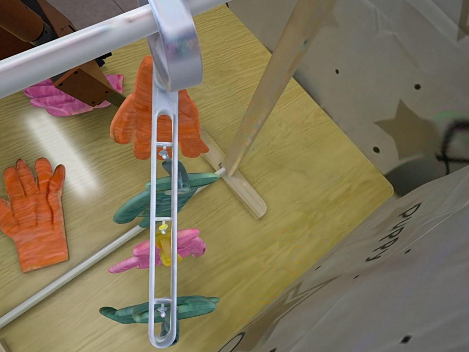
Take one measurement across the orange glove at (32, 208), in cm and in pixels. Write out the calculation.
Actual size ~ 15.4 cm
Edges: (31, 173), (34, 269)
Size in pixels = sqrt((34 - 31)**2 + (269 - 173)**2) = 96 px
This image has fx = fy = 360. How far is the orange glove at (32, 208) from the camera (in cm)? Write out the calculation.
Distance = focal length * actual size / size in pixels = 360 * 15.4 / 96 = 57.8 cm
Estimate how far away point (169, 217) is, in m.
0.258
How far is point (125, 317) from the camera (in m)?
0.391
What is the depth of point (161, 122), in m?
0.410
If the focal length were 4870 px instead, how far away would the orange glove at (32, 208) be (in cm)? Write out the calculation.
Distance = focal length * actual size / size in pixels = 4870 * 15.4 / 96 = 781.2 cm
